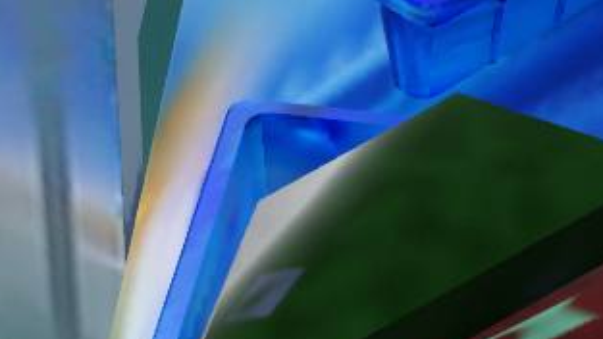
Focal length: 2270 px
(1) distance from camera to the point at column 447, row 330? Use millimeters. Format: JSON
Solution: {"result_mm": 528}
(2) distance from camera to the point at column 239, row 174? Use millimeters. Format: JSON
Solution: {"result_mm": 583}
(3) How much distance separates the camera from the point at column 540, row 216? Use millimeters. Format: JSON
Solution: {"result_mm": 531}
